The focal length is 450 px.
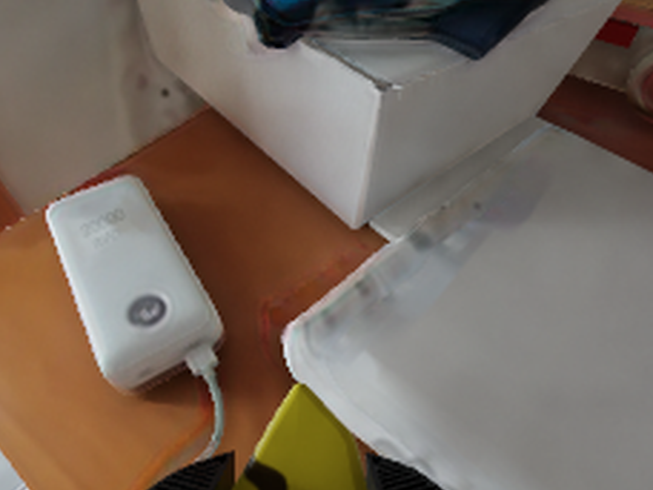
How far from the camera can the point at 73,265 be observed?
0.281 metres

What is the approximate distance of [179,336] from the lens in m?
0.249

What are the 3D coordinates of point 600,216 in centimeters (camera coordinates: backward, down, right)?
(-32.1, -2.0, 19.2)

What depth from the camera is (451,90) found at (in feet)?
0.879

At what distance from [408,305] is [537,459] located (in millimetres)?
98

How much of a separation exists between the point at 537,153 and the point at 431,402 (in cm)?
23.2

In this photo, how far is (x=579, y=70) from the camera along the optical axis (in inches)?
16.74

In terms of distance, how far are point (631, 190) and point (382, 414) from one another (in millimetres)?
259

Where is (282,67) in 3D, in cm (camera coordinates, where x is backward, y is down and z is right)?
(-29.8, -11.6, -3.0)

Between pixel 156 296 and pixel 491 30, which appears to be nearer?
pixel 491 30

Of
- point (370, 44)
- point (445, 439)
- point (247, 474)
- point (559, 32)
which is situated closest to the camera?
point (247, 474)

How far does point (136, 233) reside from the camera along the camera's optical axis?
298mm

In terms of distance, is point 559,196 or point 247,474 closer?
point 247,474

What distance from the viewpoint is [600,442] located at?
0.734 feet

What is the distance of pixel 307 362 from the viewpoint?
0.238 metres

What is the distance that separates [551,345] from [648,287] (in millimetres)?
84

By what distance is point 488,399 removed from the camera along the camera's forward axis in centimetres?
23.2
